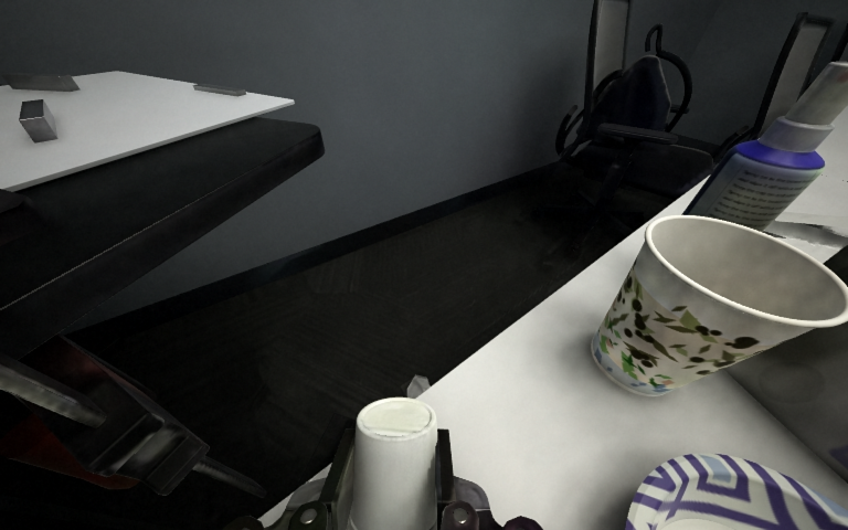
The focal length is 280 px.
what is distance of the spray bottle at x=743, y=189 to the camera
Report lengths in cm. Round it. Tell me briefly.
Roughly 21 cm.
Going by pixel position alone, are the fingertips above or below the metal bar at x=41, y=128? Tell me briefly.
The fingertips appear below the metal bar at x=41, y=128 in the photo.
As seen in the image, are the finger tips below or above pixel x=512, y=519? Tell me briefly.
In the image, the finger tips are above pixel x=512, y=519.
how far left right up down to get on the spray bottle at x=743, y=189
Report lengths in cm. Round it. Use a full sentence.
Move 25 cm to the right and 13 cm up to align with the spray bottle at x=743, y=189.
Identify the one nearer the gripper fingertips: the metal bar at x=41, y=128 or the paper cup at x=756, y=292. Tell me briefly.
The paper cup is closer.
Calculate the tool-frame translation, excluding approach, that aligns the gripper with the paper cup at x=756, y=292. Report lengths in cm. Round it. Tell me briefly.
Go 22 cm to the right and 7 cm up.
